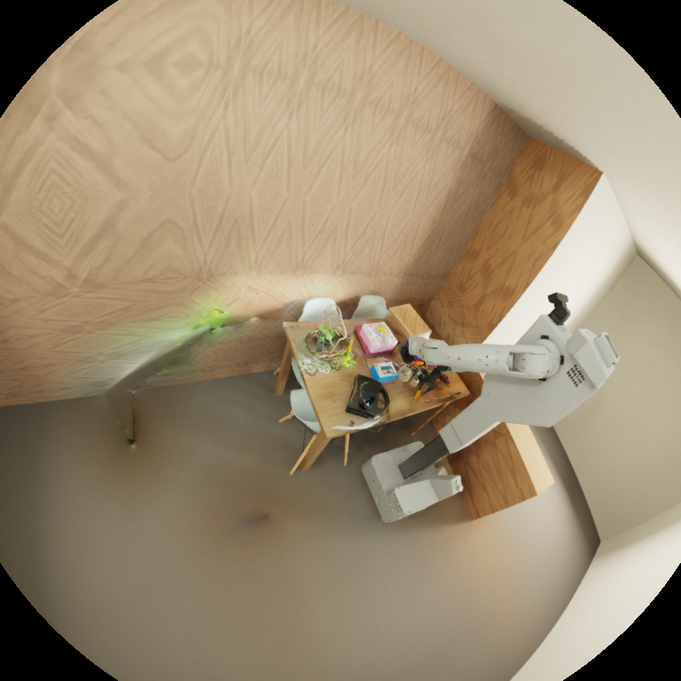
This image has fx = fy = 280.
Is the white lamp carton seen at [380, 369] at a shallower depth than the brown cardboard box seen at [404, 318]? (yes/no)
yes

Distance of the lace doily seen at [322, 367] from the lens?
approximately 1.60 metres

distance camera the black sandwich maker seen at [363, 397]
approximately 1.45 metres

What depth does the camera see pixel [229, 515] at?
approximately 1.47 metres

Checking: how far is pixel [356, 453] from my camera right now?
approximately 2.10 metres

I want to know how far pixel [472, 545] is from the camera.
approximately 1.73 metres

